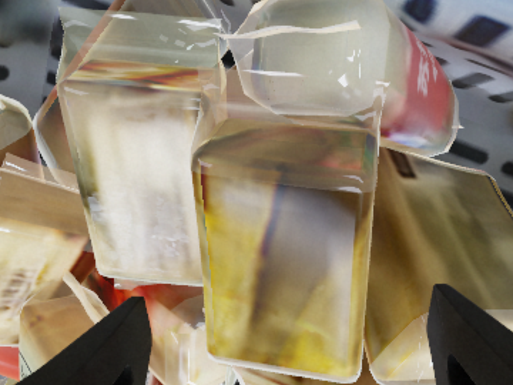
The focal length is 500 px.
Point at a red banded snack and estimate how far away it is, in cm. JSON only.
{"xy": [358, 44], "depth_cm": 10.4}
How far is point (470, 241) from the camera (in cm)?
14.7
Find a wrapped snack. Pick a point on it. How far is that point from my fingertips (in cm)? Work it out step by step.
Where the fingertips would meet: pixel (287, 310), depth ≈ 11.4 cm
Wrapped snack: pixel (274, 227), depth ≈ 11.9 cm
Ahead = object depth − fingertip depth = 11.9 − 11.4 = 0.5 cm
Right of the fingertips ≈ -0.3 cm
Down from the fingertips ≈ -1.8 cm
Total distance = √(ahead² + right² + down²) = √(0.5² + (-0.3)² + (-1.8)²) = 1.9 cm
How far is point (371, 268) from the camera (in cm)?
14.9
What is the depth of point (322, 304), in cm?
12.7
